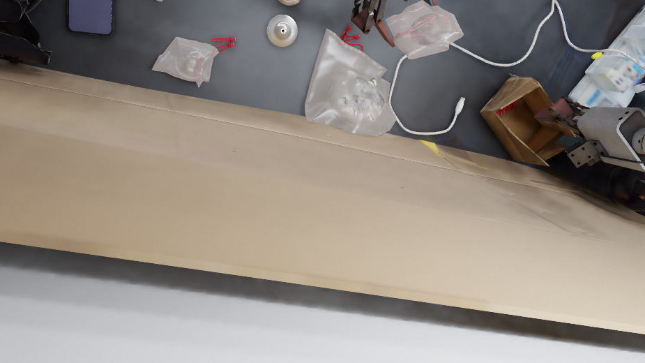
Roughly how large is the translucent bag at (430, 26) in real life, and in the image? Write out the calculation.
Physical size ~ 8.1 cm
Endpoints: (395, 44), (453, 15)
Size in pixels = sqrt((453 - 395)**2 + (44 - 15)**2) = 65 px
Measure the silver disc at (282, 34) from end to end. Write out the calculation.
Physical size ~ 5.2 cm
Endpoints: (282, 14), (282, 46)
Size in pixels = 46 - 14 = 32 px
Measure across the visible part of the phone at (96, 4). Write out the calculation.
Physical size ~ 7.1 cm
Endpoints: (67, 4), (114, 5)
Size in pixels = sqrt((114 - 67)**2 + (5 - 4)**2) = 47 px
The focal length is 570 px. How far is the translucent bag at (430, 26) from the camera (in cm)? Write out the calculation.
Distance = focal length * physical size / size in pixels = 570 * 8.1 / 65 = 71.0 cm
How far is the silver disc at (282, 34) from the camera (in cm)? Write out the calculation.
Distance = focal length * physical size / size in pixels = 570 * 5.2 / 32 = 92.6 cm
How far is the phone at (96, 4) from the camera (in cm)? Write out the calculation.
Distance = focal length * physical size / size in pixels = 570 * 7.1 / 47 = 86.1 cm
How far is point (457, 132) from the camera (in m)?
1.080
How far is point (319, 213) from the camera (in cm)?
49.6
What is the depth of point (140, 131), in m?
0.636
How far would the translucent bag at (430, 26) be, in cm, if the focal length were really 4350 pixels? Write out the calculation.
Distance = focal length * physical size / size in pixels = 4350 * 8.1 / 65 = 542.1 cm
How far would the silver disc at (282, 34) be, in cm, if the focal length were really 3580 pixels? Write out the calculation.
Distance = focal length * physical size / size in pixels = 3580 * 5.2 / 32 = 581.8 cm
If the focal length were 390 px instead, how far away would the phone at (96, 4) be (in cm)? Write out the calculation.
Distance = focal length * physical size / size in pixels = 390 * 7.1 / 47 = 58.9 cm
